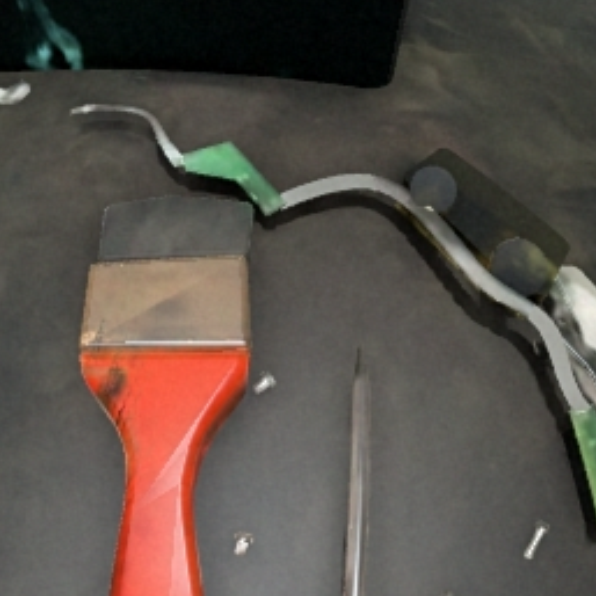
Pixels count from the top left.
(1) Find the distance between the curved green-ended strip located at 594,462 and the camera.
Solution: Roughly 15.5cm.
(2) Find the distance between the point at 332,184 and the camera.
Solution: Roughly 19.9cm.
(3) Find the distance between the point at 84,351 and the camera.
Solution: Roughly 15.5cm.
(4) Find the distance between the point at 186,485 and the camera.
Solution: Roughly 13.9cm.
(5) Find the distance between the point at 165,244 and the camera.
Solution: Roughly 17.8cm.
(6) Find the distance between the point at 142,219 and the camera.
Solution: Roughly 18.5cm.
